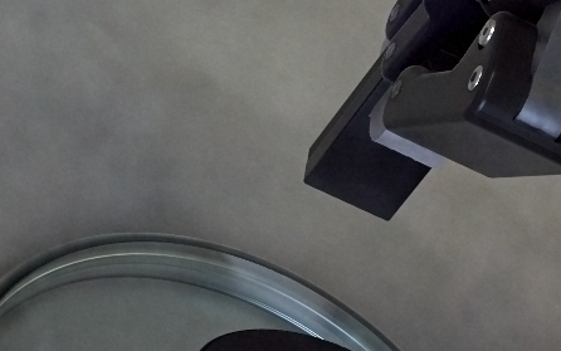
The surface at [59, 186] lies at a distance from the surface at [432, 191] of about 13cm.
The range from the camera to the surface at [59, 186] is 86cm.
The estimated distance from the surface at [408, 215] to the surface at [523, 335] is 5cm.
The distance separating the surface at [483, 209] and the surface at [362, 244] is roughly 5cm.
